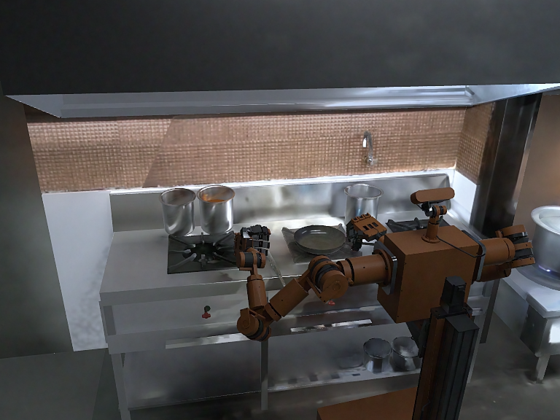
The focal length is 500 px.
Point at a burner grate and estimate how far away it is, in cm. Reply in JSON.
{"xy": [176, 243], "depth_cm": 270.9}
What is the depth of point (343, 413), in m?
2.42
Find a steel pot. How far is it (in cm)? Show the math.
Pixel: (213, 216)
Edge pixels: (215, 185), (215, 234)
Size in the image = 234 - 185 = 49 px
Actual size ≈ 28.6 cm
Depth = focal length * actual size / size in the image = 500 * 28.6 / 49 = 291.8 cm
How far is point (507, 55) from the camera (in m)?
2.01
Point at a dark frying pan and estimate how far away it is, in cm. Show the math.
Pixel: (303, 236)
Edge pixels: (294, 239), (346, 239)
Size in the image = 346 - 294 = 52 px
Actual size ≈ 27.8 cm
Depth = focal length * actual size / size in the image = 500 * 27.8 / 52 = 267.3 cm
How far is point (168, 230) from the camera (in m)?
2.75
